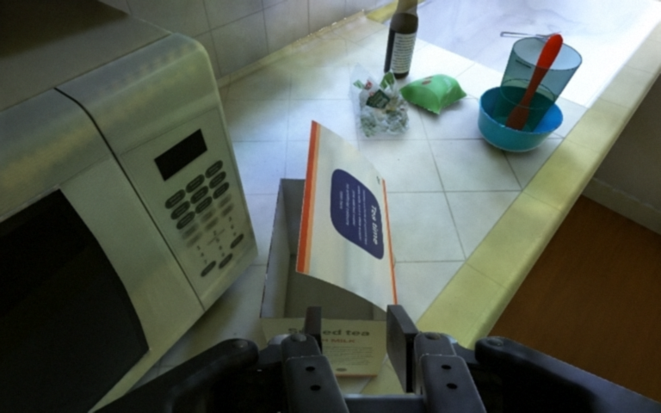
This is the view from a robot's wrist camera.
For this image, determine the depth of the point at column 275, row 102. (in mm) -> 625
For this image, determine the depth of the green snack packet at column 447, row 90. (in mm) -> 618
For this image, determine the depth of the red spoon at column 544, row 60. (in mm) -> 518
